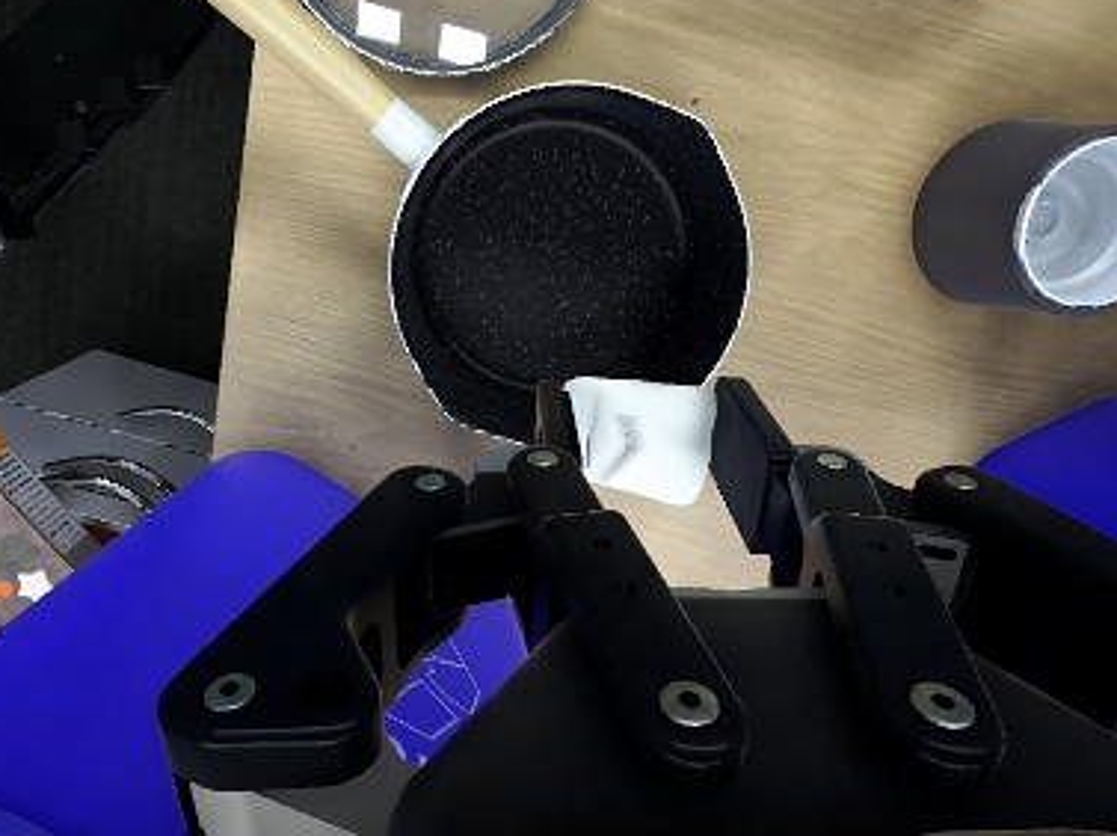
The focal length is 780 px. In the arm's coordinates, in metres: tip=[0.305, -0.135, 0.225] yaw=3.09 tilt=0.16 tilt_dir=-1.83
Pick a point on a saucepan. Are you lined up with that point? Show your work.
Saucepan: pixel (617, 235)
Where the gripper would land: (538, 271)
Gap right in the image ≈ 0.042 m
Gap up in the image ≈ 0.019 m
Image right, in the arm's axes = (cos(yaw), sin(yaw)) = (cos(3.09), sin(3.09)) = (-0.999, 0.052)
Image up, in the arm's axes = (-sin(yaw), cos(yaw)) = (-0.052, -0.999)
Move = gap right * image right + gap up * image up = 0.042 * (-0.999, 0.052) + 0.019 * (-0.052, -0.999) = (-0.043, -0.017) m
Target = tip + move = (0.305, -0.135) + (-0.043, -0.017) = (0.262, -0.152) m
Distance to move = sqrt((-0.043)^2 + (-0.017)^2) = 0.046 m
Lined up (within 0.02 m)? 0.046 >= 0.02, so no
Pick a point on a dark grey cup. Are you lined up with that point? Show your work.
Dark grey cup: pixel (999, 155)
Where the gripper would land: (538, 271)
Gap right in the image ≈ 0.219 m
Gap up in the image ≈ 0.061 m
Image right, in the arm's axes = (cos(yaw), sin(yaw)) = (cos(3.09), sin(3.09)) = (-0.999, 0.052)
Image up, in the arm's axes = (-sin(yaw), cos(yaw)) = (-0.052, -0.999)
Move = gap right * image right + gap up * image up = 0.219 * (-0.999, 0.052) + 0.061 * (-0.052, -0.999) = (-0.222, -0.050) m
Target = tip + move = (0.305, -0.135) + (-0.222, -0.050) = (0.083, -0.185) m
Distance to move = sqrt((-0.222)^2 + (-0.050)^2) = 0.228 m
Lined up (within 0.02 m)? 0.228 >= 0.02, so no
